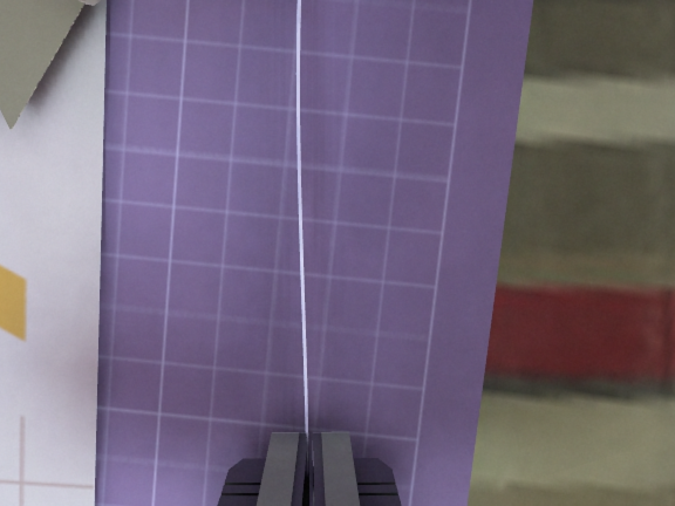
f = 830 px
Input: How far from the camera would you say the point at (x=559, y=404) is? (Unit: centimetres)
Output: 16.2 centimetres
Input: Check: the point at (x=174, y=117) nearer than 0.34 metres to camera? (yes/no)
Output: yes
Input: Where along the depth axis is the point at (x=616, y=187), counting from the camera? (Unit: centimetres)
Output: 15.6 centimetres
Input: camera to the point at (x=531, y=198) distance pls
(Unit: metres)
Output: 0.156 metres
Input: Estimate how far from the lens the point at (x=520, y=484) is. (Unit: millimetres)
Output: 164 millimetres
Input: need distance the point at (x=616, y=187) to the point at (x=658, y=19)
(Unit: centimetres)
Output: 3.1 centimetres
